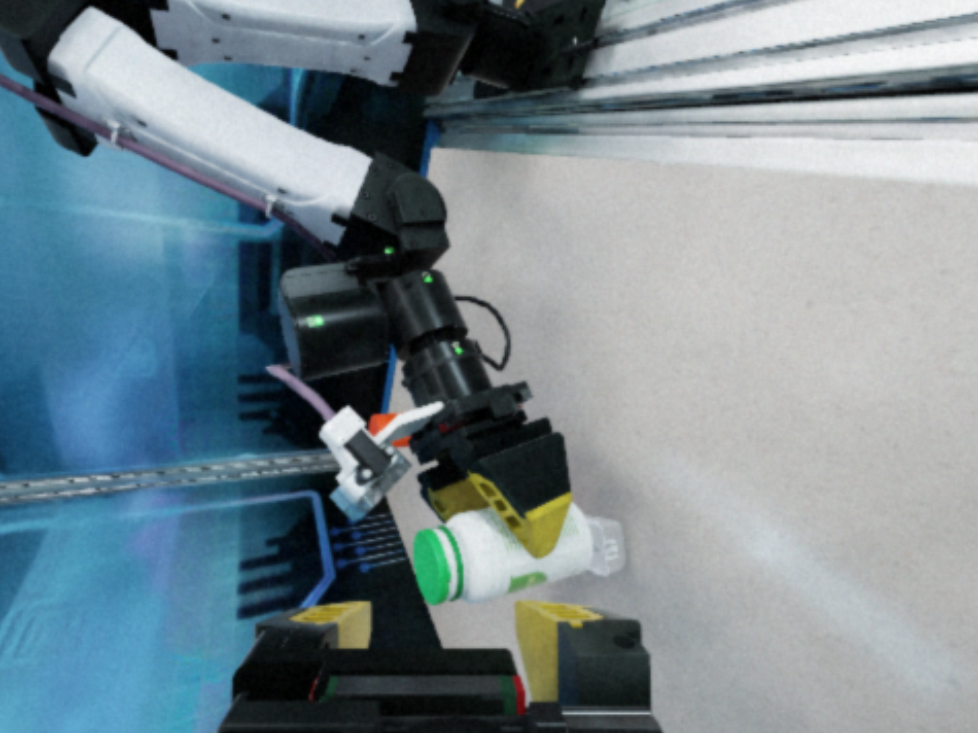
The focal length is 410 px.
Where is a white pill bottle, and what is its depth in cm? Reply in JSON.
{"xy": [451, 561], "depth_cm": 22.5}
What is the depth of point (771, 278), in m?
0.238
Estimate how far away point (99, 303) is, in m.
0.668
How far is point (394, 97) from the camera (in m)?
0.690
